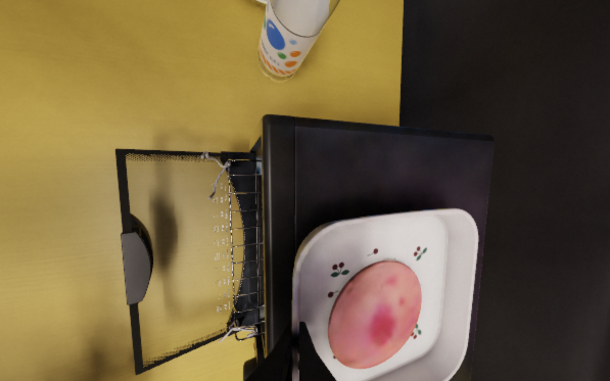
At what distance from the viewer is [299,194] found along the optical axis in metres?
0.135

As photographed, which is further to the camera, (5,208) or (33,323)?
(33,323)

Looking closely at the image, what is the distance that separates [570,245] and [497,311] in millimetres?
181

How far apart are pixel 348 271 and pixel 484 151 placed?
7.26 inches

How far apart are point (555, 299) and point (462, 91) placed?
0.371 metres

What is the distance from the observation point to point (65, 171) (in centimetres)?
23.8

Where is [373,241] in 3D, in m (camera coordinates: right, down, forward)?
(0.050, 0.036, 0.140)

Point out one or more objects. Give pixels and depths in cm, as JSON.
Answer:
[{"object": "clear bottle", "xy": [299, 12], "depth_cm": 16.6}, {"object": "pink oval disc", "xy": [360, 334], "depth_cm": 14.2}, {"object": "white square dish", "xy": [442, 278], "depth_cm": 16.9}]

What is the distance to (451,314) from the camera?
0.551 ft

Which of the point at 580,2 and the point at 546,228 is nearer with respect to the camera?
the point at 580,2

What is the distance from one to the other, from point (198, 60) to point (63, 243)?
0.293 meters

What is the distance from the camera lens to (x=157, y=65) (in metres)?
0.255

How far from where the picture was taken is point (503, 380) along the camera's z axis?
0.380 m

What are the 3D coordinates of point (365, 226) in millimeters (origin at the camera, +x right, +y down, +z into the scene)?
(43, 24, 136)

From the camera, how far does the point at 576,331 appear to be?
0.273 m

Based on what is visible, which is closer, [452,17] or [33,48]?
[33,48]

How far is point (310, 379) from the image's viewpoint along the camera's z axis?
7.2 centimetres

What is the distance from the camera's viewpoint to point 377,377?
157mm
